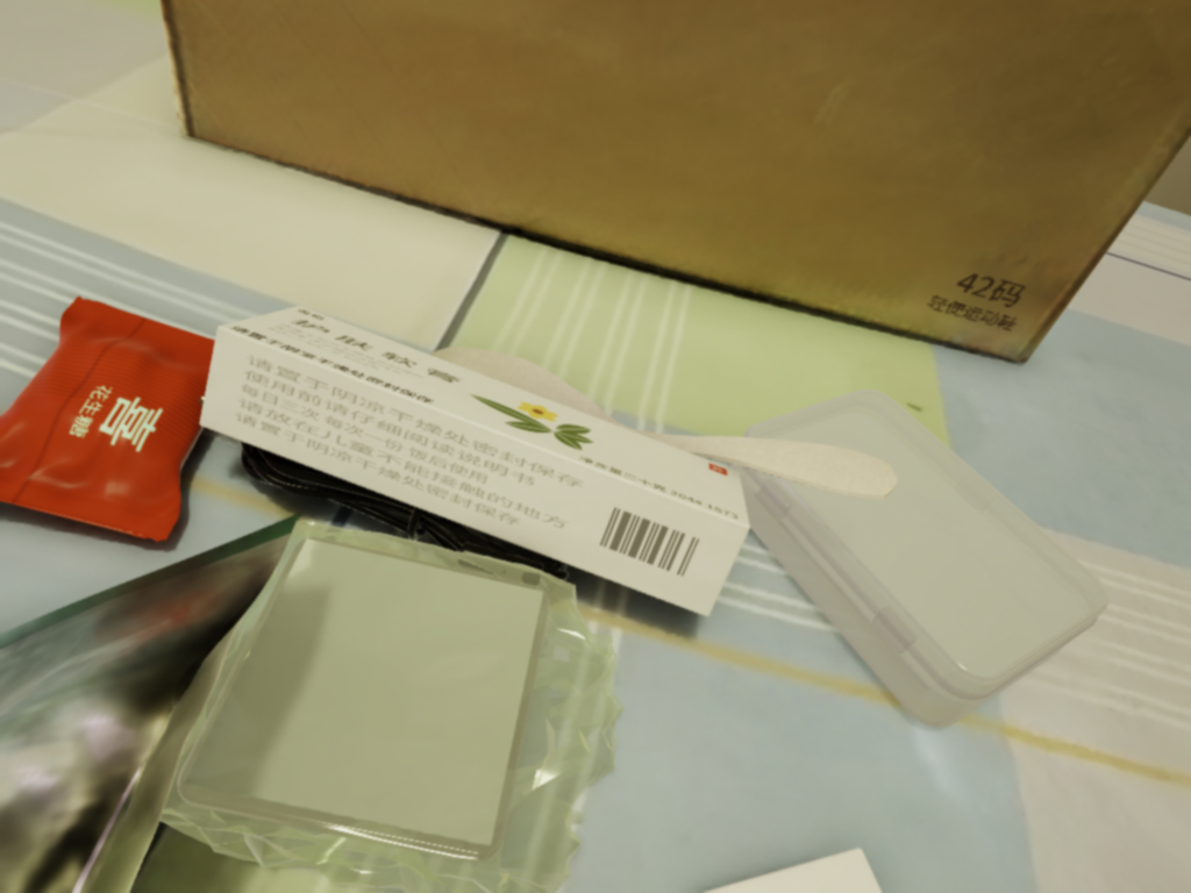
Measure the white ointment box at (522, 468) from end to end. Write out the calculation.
True span ≈ 12.5 cm
Endpoints: (212, 351), (739, 550)
Span in pixels = √((739 − 212)² + (550 − 351)²) = 563 px
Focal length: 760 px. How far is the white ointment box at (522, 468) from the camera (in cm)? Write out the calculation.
Distance from the camera = focal length × true span ÷ span in pixels = 760 × 12.5 ÷ 563 = 16.9 cm
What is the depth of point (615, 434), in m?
0.195
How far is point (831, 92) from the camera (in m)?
0.242
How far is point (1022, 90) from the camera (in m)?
0.234
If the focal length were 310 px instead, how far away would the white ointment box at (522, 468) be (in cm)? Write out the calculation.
Distance from the camera = focal length × true span ÷ span in pixels = 310 × 12.5 ÷ 563 = 6.9 cm
